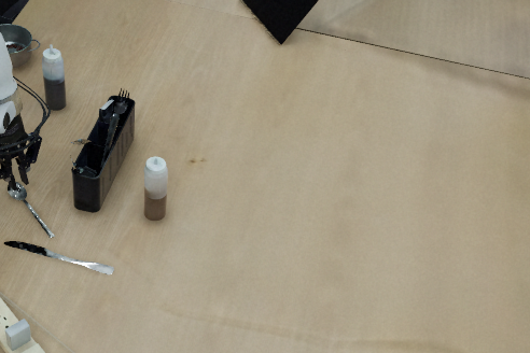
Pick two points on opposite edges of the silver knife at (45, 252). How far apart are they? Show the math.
Actual size ≈ 22.7 cm
Edges: (6, 241), (112, 271)
Size in pixels = √((112 − 6)² + (271 − 241)²) = 110 px
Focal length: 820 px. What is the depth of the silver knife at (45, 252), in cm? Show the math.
Depth = focal length × actual size ÷ size in pixels = 820 × 22.7 ÷ 110 = 169.2 cm
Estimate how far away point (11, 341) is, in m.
1.441
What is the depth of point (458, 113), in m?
2.113
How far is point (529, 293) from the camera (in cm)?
173.4
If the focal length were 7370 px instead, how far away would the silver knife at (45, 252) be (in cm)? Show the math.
Depth = focal length × actual size ÷ size in pixels = 7370 × 22.7 ÷ 110 = 1520.9 cm
